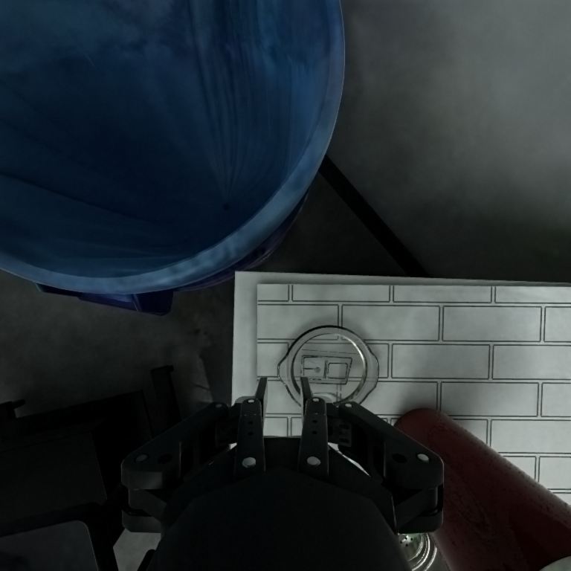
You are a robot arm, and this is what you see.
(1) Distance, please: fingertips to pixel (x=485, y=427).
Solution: 0.213 m
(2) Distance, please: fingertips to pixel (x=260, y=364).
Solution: 0.053 m
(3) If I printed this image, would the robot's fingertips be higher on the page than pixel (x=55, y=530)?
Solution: yes
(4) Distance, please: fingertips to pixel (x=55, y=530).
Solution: 0.362 m
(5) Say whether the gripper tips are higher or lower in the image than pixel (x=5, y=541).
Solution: higher
